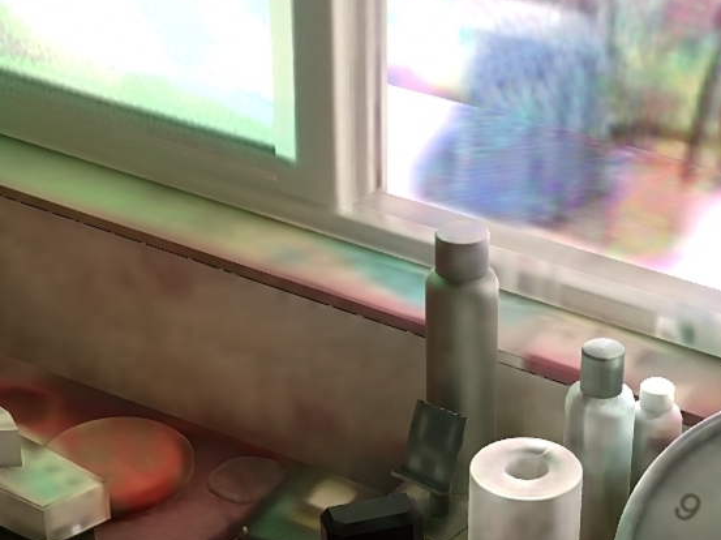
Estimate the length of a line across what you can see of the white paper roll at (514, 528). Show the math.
Physical size: about 9.9 cm
Endpoints: (468, 527), (579, 530)
Size in the image = sqrt((579 - 468)^2 + (530 - 527)^2) = 111 px
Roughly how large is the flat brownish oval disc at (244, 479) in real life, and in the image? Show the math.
Physical size: about 8.0 cm
Endpoints: (215, 494), (278, 463)
Size in the image = sqrt((278 - 215)^2 + (494 - 463)^2) = 70 px
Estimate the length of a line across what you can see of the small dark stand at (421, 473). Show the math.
Physical size: about 6.3 cm
Endpoints: (391, 473), (455, 473)
Size in the image = 455 - 391 = 64 px
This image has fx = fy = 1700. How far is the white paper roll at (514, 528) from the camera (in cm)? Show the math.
Distance from the camera = focal length * physical size / size in the image = 1700 * 9.9 / 111 = 151.6 cm
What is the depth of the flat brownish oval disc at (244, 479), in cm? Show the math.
Distance from the camera = focal length * physical size / size in the image = 1700 * 8.0 / 70 = 194.3 cm
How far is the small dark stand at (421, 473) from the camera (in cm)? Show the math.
Distance from the camera = focal length * physical size / size in the image = 1700 * 6.3 / 64 = 167.3 cm
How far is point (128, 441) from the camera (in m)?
1.880
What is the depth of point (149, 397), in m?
2.012
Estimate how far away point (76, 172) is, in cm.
204.7
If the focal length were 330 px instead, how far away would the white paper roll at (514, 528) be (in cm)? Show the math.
Distance from the camera = focal length * physical size / size in the image = 330 * 9.9 / 111 = 29.4 cm
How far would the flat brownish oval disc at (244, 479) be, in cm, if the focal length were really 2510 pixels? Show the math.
Distance from the camera = focal length * physical size / size in the image = 2510 * 8.0 / 70 = 286.9 cm
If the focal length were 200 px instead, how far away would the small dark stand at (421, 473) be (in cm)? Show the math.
Distance from the camera = focal length * physical size / size in the image = 200 * 6.3 / 64 = 19.7 cm
